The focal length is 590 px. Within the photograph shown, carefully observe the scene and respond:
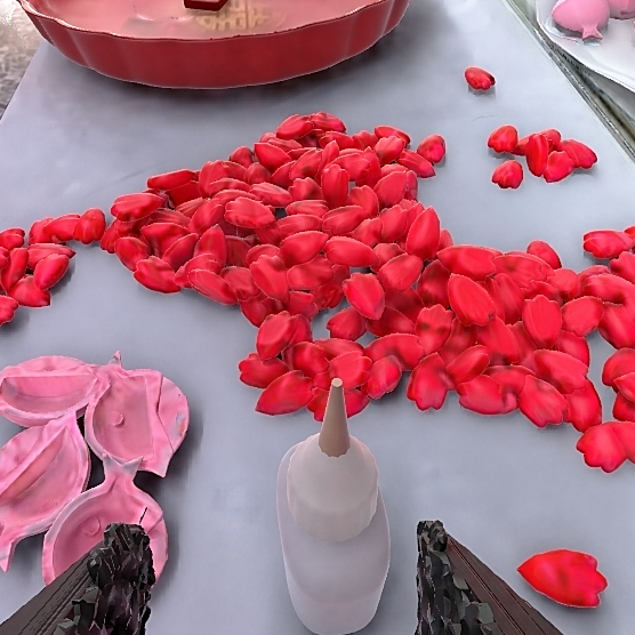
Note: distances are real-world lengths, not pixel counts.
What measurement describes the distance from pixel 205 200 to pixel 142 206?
29mm

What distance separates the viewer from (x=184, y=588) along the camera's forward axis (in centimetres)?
16.3

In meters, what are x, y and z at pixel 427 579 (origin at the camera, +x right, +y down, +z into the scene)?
(0.016, 0.037, 0.088)

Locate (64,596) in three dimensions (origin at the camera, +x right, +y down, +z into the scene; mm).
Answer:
(-29, 32, 70)

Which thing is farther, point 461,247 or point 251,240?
point 251,240

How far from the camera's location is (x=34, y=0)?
331 mm

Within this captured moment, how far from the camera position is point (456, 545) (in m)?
0.088

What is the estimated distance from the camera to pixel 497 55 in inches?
13.21

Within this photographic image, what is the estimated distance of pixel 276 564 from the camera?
0.167 m

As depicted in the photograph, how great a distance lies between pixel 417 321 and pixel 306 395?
0.048m

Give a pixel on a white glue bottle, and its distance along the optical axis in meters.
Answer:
(328, 491), 0.112 meters

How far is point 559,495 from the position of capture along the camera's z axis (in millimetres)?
179

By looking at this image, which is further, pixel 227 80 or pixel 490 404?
pixel 227 80

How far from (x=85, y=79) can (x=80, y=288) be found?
0.535 ft

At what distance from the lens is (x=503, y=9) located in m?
0.371

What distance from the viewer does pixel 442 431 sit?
0.628 ft

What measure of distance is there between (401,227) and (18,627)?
0.615ft

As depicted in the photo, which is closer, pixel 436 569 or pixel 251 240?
pixel 436 569
